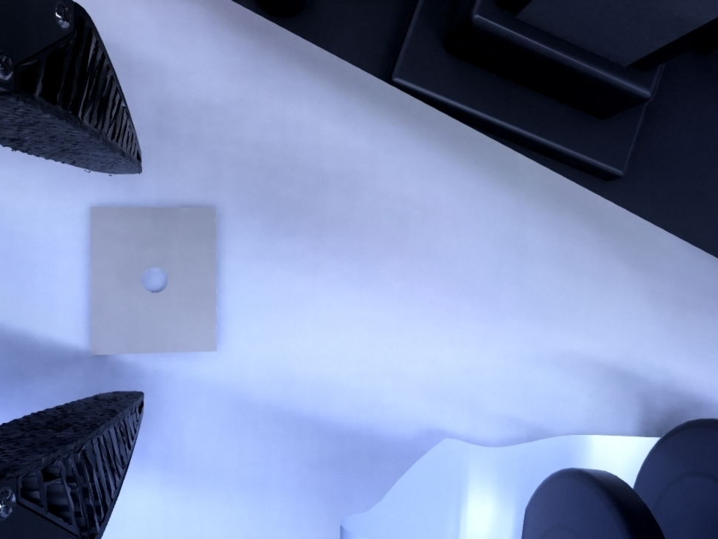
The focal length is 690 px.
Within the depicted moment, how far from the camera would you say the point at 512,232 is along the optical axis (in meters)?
0.24

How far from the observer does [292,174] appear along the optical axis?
229mm

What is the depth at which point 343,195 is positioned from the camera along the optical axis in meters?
0.23

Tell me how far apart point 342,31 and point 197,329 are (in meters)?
0.48

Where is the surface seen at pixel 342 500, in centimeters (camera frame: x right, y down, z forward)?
(-0.5, 7.7, 23.1)

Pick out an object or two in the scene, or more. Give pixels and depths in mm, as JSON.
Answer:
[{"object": "light grey square", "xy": [116, 275], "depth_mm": 217}]

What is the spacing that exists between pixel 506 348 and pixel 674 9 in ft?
1.11

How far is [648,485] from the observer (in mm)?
229

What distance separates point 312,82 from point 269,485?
136mm

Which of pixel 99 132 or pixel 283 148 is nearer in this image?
pixel 99 132

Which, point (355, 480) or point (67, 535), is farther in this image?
point (355, 480)

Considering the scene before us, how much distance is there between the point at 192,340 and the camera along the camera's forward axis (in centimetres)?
22.1

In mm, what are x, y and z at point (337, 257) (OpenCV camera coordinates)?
(-7, -4, 230)

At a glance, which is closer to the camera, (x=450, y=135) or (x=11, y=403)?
(x=11, y=403)

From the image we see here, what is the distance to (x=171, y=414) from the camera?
0.730 ft

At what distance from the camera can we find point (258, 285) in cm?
22.6

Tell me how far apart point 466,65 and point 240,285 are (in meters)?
0.46

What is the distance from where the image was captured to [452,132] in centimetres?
24.8
